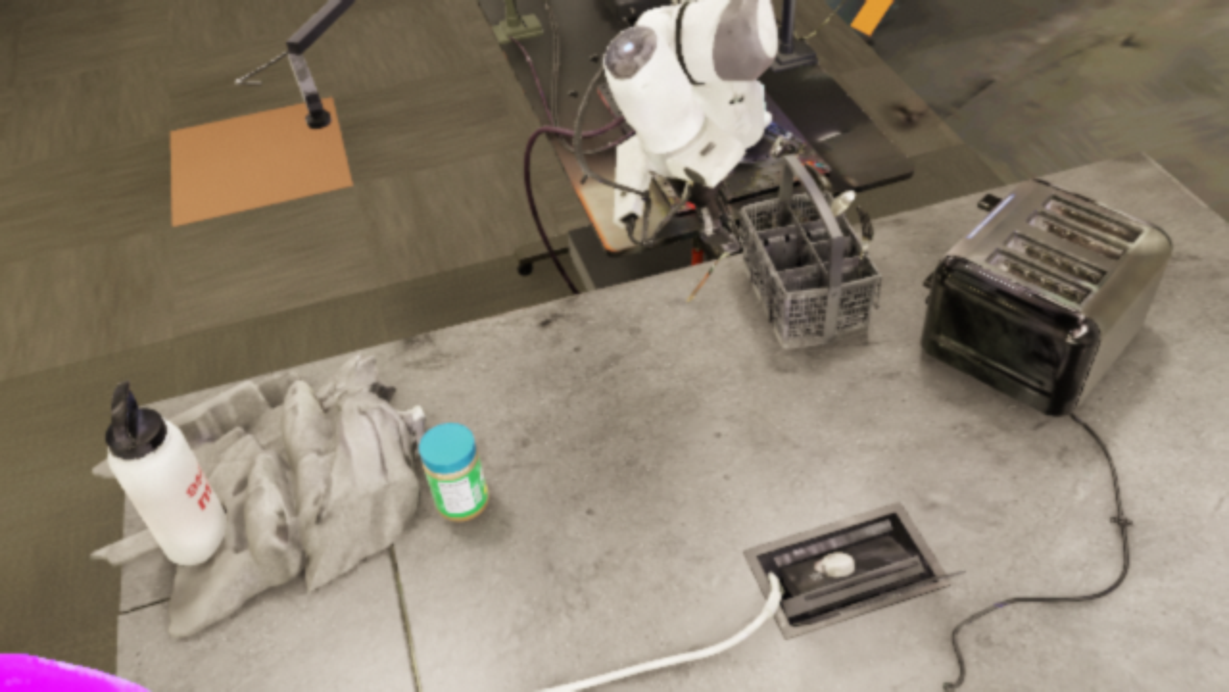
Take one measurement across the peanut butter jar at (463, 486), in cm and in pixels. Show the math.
Physical size: about 7.3 cm
Edges: (432, 495), (485, 480)
Size in the image = sqrt((485 - 432)^2 + (495 - 480)^2) = 55 px
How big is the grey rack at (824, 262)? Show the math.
Physical size: about 25.7 cm
Edges: (774, 198), (844, 337)
Size in the image = sqrt((844 - 774)^2 + (337 - 198)^2) = 156 px
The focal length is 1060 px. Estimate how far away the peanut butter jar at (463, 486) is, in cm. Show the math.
Distance = focal length * physical size / size in the image = 1060 * 7.3 / 55 = 140.7 cm
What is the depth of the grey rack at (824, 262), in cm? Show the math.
Distance = focal length * physical size / size in the image = 1060 * 25.7 / 156 = 174.6 cm
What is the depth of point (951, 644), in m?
1.273
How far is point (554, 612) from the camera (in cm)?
133.7
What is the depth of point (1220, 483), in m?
1.414
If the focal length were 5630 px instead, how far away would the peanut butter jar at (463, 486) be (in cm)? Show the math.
Distance = focal length * physical size / size in the image = 5630 * 7.3 / 55 = 747.3 cm
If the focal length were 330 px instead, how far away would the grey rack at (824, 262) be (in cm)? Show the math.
Distance = focal length * physical size / size in the image = 330 * 25.7 / 156 = 54.4 cm
